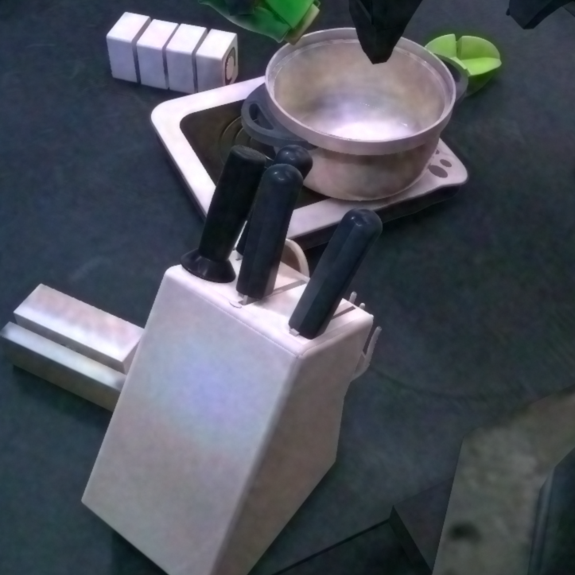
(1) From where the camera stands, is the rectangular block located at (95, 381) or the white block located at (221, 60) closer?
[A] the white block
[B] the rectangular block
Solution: B
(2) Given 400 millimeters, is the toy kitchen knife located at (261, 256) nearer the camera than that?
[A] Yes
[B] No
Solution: A
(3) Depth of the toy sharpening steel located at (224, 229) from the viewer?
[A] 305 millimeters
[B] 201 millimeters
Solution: A
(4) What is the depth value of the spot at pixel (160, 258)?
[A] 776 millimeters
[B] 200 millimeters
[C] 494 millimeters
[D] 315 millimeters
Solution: C
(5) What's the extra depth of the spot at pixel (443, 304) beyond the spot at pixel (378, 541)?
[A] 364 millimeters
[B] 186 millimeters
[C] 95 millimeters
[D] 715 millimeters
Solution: C
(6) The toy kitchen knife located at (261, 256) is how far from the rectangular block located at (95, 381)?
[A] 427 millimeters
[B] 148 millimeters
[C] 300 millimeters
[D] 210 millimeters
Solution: B
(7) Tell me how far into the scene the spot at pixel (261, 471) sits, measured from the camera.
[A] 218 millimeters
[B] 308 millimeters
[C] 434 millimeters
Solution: B
